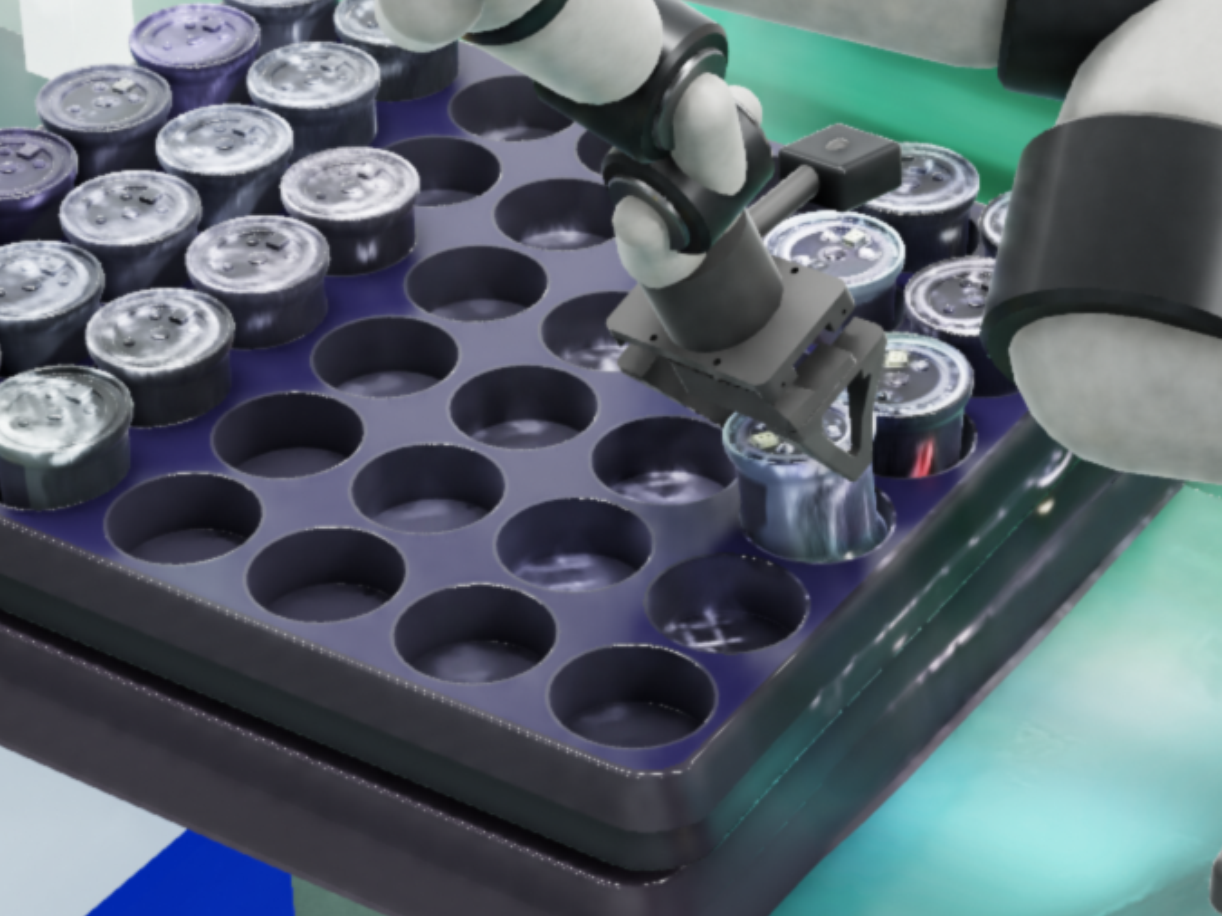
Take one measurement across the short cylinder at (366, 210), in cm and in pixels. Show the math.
Real size ~ 6.5 cm
Edges: (287, 210), (414, 210)
Size in the image = 414 - 287 = 127 px
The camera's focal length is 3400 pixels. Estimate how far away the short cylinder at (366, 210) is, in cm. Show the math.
Distance from the camera = focal length * real size / size in the image = 3400 * 6.5 / 127 = 174.0 cm
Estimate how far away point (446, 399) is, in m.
1.677
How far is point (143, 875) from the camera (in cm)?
193.8
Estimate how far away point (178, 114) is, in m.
1.872
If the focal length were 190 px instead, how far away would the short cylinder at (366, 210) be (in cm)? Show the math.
Distance from the camera = focal length * real size / size in the image = 190 * 6.5 / 127 = 9.7 cm
